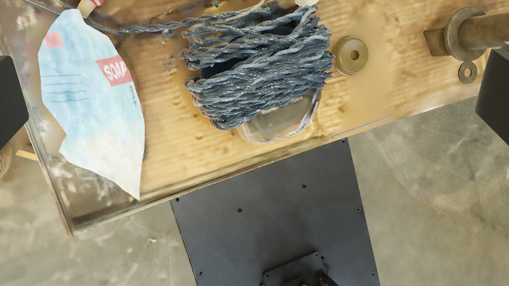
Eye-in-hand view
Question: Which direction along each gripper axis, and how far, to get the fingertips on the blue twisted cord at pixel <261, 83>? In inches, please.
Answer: Right: 0.4 inches, down: 4.7 inches, forward: 11.3 inches.

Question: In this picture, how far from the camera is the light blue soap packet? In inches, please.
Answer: 14.7 inches.

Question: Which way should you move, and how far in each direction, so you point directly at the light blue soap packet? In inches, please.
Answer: Left: 4.8 inches, down: 4.9 inches.

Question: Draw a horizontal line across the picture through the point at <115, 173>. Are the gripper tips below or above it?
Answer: Above.

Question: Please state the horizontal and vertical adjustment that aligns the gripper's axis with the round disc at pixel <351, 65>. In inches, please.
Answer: Right: 4.4 inches, down: 5.5 inches.

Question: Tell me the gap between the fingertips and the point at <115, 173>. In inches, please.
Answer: 14.3 inches.

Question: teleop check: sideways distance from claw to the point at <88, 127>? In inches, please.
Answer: Left: 5.5 inches.

